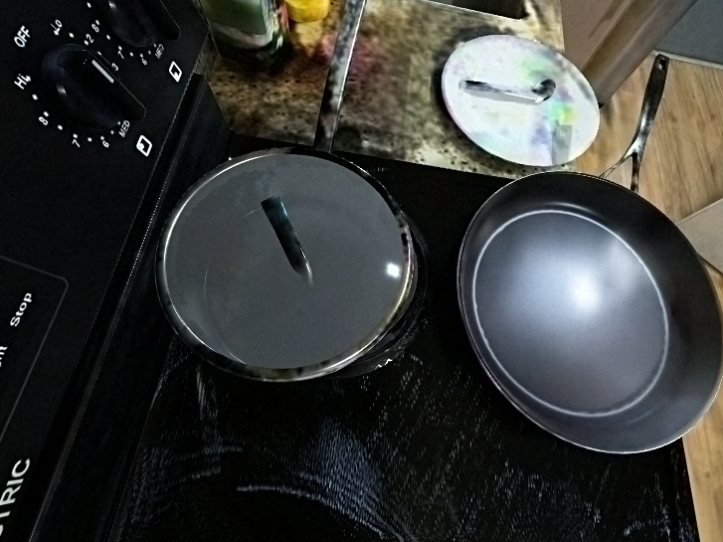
Prompt: For the log: distance between the spot at 561,128 and the pan at 615,323?
(A) 0.180 m
(B) 0.345 m
(C) 1.271 m
(D) 0.662 m
Response: (B)

Prompt: Need depth of the pan at 615,323 from the camera.
(A) 0.219 m
(B) 0.425 m
Response: (B)

Prompt: Please verify whether the lens is less than 0.29 m from the spot at 494,261.
(A) Yes
(B) No
Response: (B)

Prompt: The spot at 303,441 — depth?
(A) 0.387 m
(B) 0.584 m
(C) 0.881 m
(D) 0.257 m
Response: (A)

